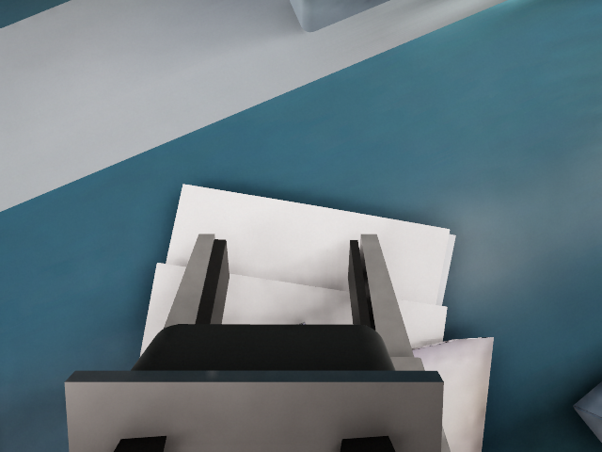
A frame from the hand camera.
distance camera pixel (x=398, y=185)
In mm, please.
About 172 mm.
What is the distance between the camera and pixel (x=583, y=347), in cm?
Around 17 cm.
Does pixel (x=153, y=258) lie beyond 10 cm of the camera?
yes
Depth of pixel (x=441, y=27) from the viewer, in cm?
Roughly 18 cm.
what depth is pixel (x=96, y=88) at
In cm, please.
I'd say 17 cm.
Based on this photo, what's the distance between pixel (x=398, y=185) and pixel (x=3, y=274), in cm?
They're about 12 cm apart.
